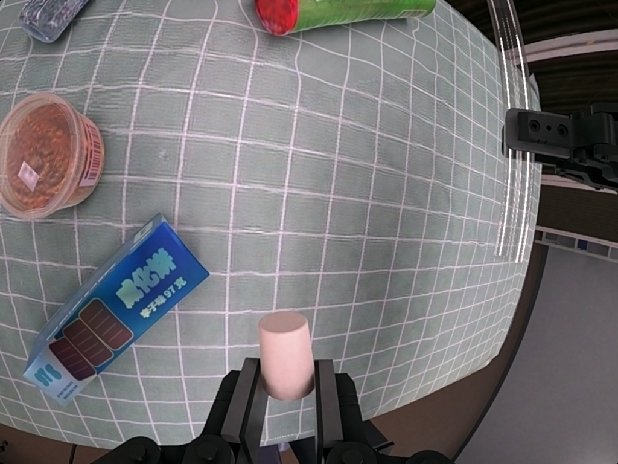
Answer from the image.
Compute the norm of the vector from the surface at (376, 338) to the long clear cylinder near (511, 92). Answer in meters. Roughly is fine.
0.31 m

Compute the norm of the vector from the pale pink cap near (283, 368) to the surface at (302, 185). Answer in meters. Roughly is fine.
0.19 m

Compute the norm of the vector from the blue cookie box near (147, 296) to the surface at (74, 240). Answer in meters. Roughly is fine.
0.09 m

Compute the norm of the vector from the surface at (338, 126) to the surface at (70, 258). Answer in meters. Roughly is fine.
0.28 m

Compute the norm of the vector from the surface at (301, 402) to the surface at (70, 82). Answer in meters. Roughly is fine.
0.43 m

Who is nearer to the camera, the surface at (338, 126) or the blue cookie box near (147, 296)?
the blue cookie box near (147, 296)

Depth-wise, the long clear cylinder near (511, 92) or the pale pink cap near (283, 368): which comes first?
the pale pink cap

